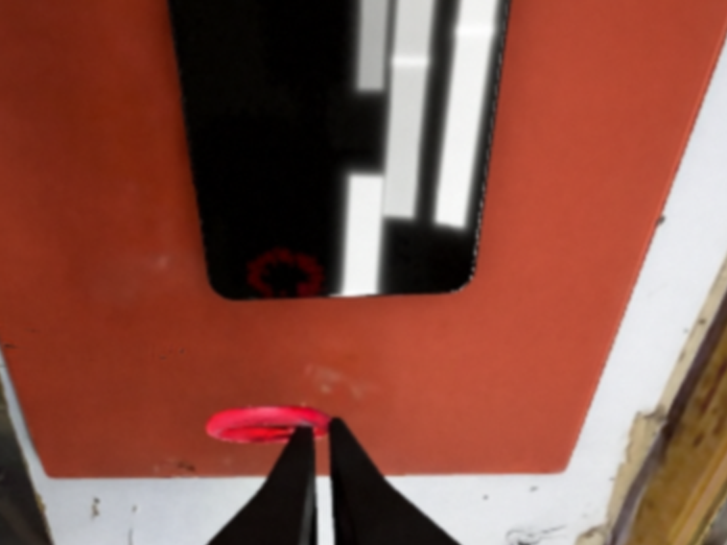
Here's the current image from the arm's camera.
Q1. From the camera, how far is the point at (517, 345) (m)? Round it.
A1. 0.17 metres.

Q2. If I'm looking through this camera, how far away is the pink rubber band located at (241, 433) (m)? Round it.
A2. 0.11 metres.

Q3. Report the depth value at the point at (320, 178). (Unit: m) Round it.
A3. 0.12 metres.

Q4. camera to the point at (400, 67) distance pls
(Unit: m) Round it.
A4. 0.12 metres.

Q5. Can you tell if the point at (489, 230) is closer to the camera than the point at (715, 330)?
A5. Yep.

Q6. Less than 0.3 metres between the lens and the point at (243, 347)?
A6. Yep.

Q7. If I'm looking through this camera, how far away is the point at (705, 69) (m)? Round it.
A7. 0.13 metres.

